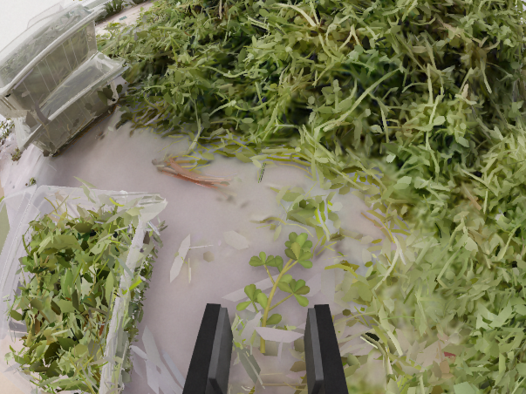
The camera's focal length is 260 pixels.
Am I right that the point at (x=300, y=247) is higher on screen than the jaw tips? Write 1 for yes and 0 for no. 1.
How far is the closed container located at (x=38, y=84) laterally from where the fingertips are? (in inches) Roughly 7.7 inches left for the closed container located at (x=38, y=84).
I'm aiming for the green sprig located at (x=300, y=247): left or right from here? Should be right.
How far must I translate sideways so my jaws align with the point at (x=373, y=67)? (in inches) Roughly 3.1 inches right for the point at (x=373, y=67).
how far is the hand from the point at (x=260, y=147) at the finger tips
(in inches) About 5.0 inches.
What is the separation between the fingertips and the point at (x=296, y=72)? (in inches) About 7.3 inches from the point at (x=296, y=72).
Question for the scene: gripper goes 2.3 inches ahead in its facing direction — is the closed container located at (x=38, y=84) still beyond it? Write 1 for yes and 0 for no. 1
